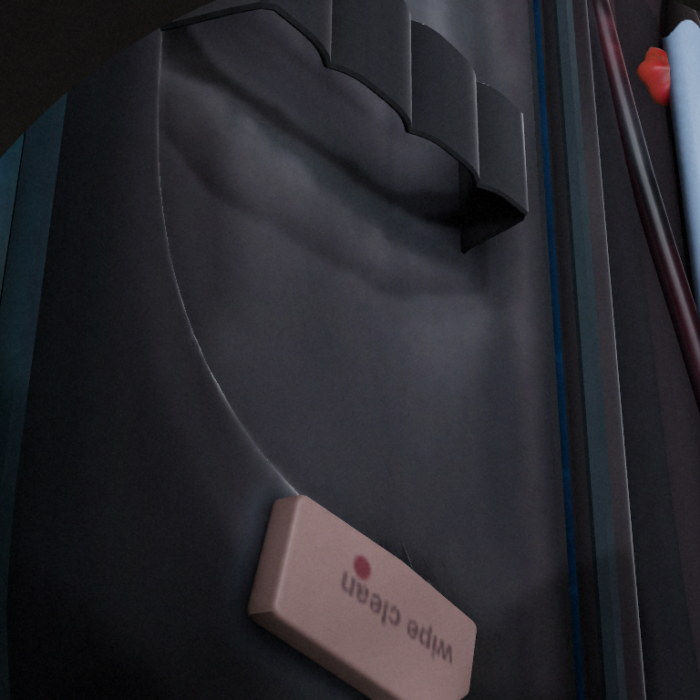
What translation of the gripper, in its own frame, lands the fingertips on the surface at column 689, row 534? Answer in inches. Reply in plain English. Measured from the fingertips in the gripper frame, the surface at column 689, row 534 lies 1.5 inches to the right, 0.6 inches down and 1.6 inches forward.
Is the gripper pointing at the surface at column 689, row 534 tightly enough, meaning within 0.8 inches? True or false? False.
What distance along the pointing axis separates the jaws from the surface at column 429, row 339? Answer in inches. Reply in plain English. Counting only the direction the gripper points, the surface at column 429, row 339 is ahead of the jaw tips by 1.8 inches.
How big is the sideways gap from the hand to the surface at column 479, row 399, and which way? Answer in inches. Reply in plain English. The TCP must translate sideways to align with the surface at column 479, row 399, by 0.3 inches to the right.
